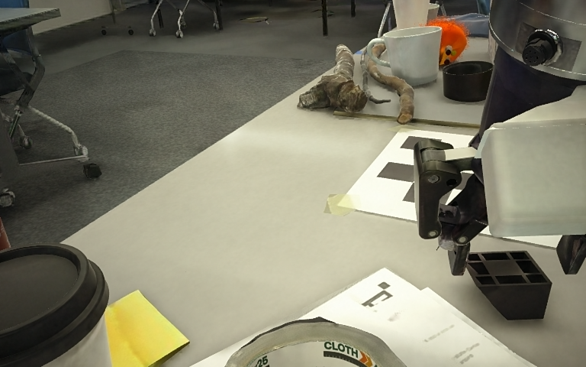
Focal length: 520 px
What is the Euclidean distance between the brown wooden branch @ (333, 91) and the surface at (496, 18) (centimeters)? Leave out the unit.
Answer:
51.6
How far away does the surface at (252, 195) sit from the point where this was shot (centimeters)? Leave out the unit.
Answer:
54.6
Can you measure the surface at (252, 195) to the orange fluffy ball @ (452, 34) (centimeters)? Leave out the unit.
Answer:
51.3
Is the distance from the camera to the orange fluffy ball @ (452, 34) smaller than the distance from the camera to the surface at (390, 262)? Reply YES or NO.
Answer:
NO
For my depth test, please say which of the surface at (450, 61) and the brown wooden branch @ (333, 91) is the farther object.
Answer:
surface at (450, 61)
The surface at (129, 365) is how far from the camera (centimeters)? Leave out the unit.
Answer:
33.8
